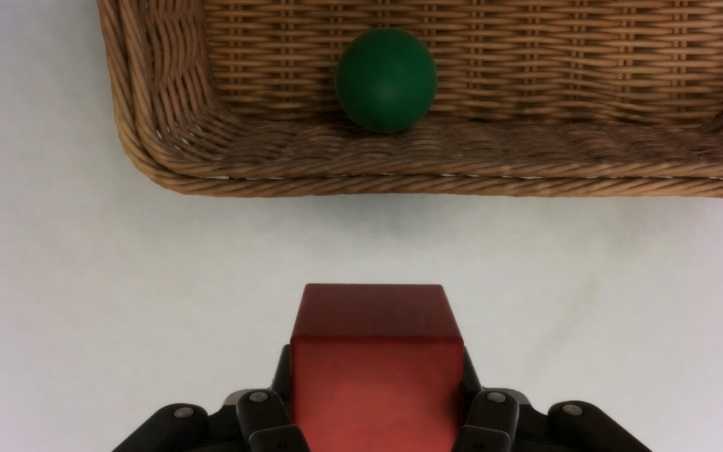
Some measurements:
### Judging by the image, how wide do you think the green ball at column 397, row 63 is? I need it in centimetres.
4.3

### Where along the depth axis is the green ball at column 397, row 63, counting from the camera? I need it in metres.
0.247

